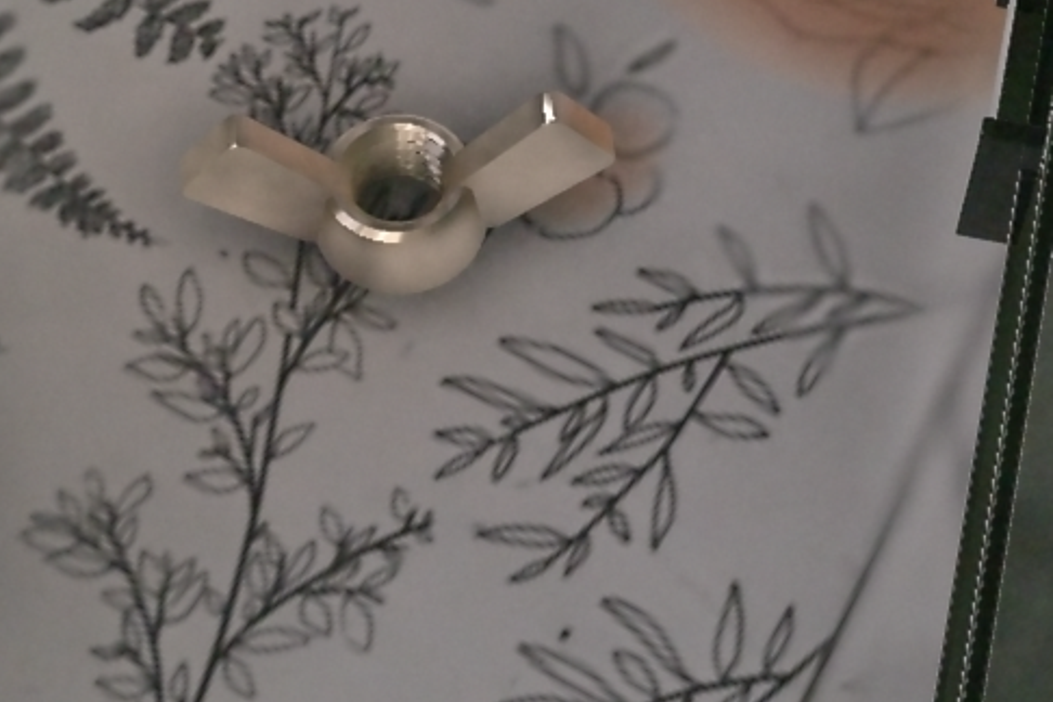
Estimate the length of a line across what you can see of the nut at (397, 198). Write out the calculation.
Physical size ≈ 3.2 cm
Opposite edges: (223, 212), (573, 185)
Size in the image = √((573 - 223)² + (212 - 185)²) = 351 px
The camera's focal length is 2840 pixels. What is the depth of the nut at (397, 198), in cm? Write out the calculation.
Depth = focal length × physical size / size in the image = 2840 × 3.2 / 351 = 25.9 cm
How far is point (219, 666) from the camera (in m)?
0.24
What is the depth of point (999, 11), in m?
0.27
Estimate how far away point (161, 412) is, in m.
0.26
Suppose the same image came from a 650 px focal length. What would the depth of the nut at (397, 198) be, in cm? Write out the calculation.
Depth = focal length × physical size / size in the image = 650 × 3.2 / 351 = 5.9 cm
